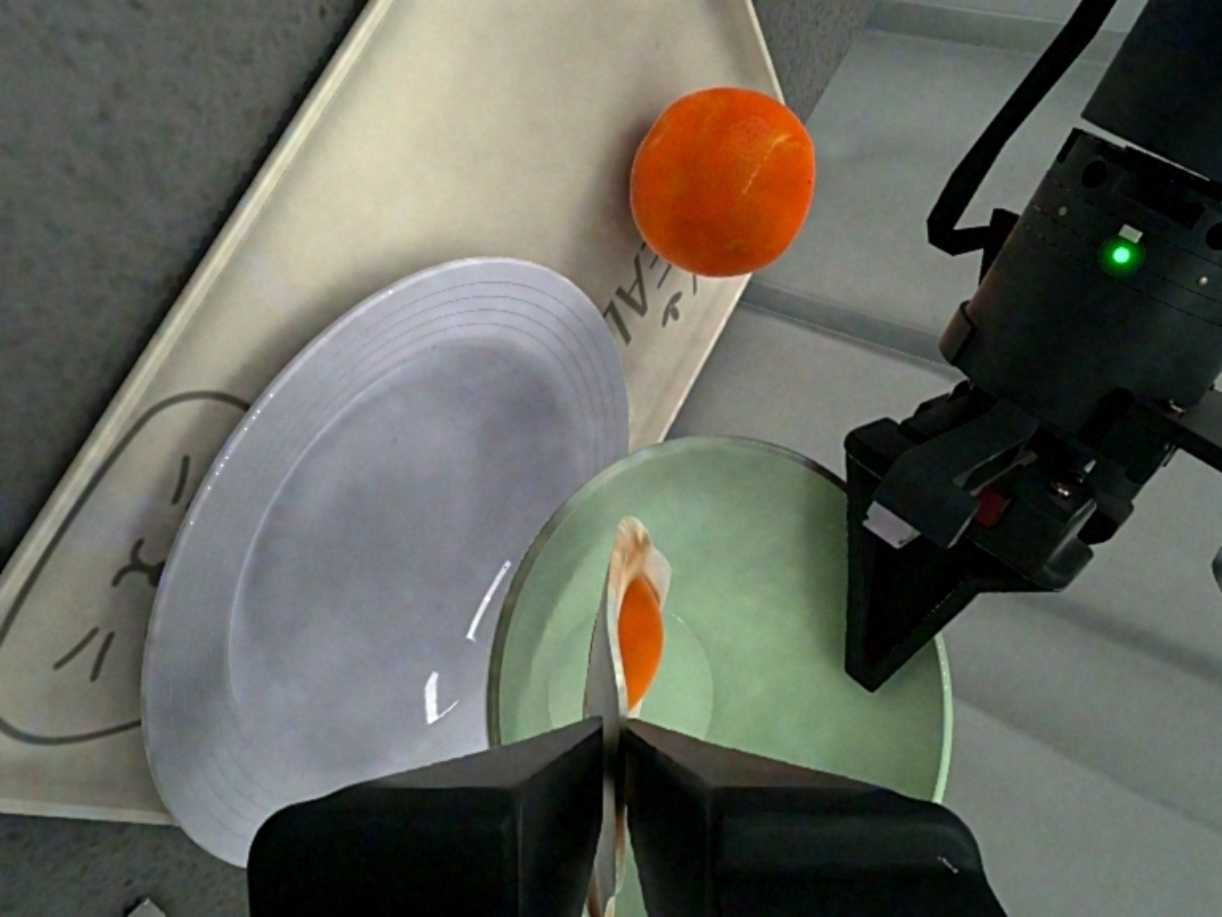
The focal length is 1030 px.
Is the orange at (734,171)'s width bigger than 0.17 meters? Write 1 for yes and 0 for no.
0
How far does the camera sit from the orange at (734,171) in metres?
0.388 meters
